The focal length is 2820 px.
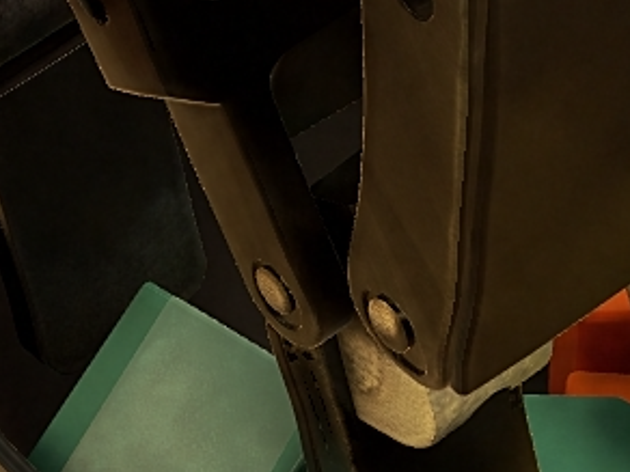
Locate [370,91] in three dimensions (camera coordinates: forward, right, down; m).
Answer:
(0.206, 0.004, -0.011)

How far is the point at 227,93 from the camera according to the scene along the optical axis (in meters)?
0.23

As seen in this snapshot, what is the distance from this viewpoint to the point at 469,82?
0.637 feet

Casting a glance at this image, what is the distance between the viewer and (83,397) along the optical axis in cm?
29.3

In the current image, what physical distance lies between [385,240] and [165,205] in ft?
0.30

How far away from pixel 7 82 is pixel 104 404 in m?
0.03

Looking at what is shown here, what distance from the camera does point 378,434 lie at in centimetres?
25.5

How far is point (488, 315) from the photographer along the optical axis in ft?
0.70

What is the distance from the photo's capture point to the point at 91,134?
0.29 metres

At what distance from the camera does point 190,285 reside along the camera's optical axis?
12.24 inches

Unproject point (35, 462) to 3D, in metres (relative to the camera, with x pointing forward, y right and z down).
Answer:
(0.292, -0.029, 0.024)

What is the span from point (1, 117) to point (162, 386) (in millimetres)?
32

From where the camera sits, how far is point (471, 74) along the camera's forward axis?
0.19m

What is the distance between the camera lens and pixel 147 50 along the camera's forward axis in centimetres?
22.4

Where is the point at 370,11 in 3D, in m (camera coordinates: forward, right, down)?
(0.201, 0.004, -0.016)
